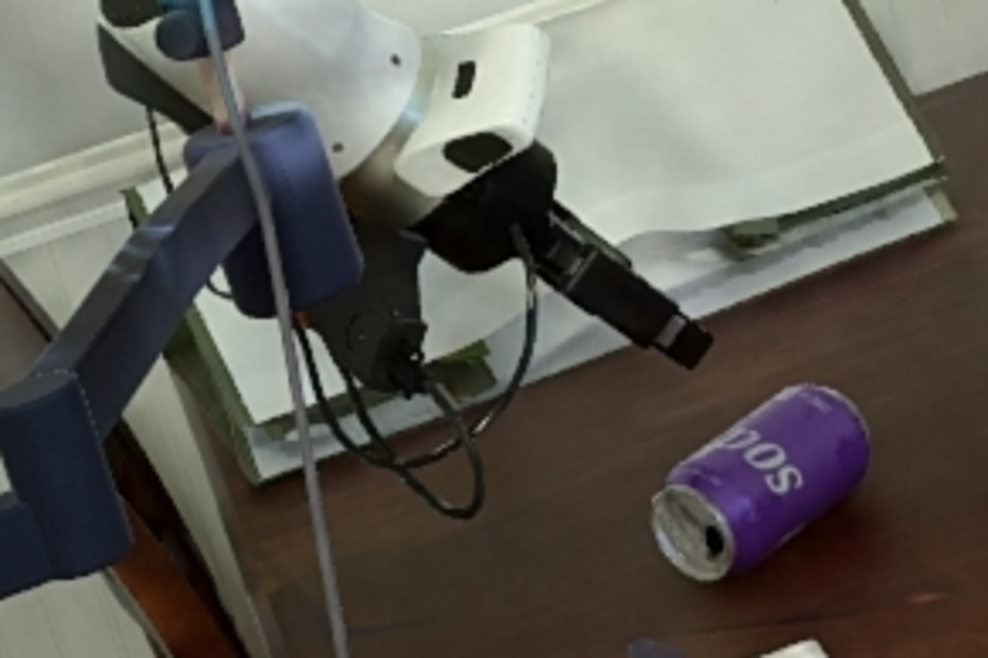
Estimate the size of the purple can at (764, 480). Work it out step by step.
Actual size ≈ 13.0 cm
Edges: (664, 552), (858, 413)
Size in the image = √((858 − 664)² + (552 − 413)²) = 239 px
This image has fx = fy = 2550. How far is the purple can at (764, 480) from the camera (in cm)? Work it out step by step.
Distance from the camera = focal length × actual size / size in the image = 2550 × 13.0 / 239 = 138.7 cm
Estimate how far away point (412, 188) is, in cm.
119.8
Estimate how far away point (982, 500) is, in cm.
135.1
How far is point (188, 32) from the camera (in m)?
0.923
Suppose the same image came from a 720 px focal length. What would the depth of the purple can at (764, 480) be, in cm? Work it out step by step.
Distance from the camera = focal length × actual size / size in the image = 720 × 13.0 / 239 = 39.2 cm
